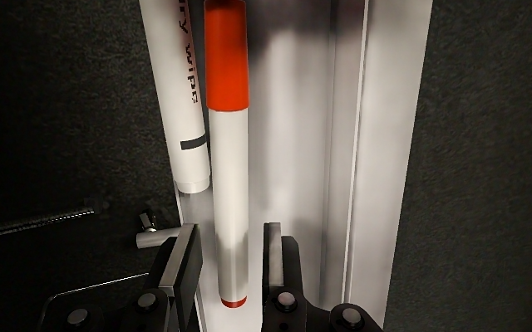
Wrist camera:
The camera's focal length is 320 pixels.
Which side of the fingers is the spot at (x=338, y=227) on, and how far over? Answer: Right: 1.9 inches.
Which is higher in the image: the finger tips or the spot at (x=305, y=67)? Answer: The spot at (x=305, y=67).
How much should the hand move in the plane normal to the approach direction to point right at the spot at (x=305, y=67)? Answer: Right: 1.2 inches / up: 2.8 inches.
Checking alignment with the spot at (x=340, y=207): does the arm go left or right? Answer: Right.
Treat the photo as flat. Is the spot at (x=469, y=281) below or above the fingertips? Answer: Below.
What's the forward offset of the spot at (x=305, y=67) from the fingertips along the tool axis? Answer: ~0.8 inches.
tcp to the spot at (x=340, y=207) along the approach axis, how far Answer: ~0.2 inches.
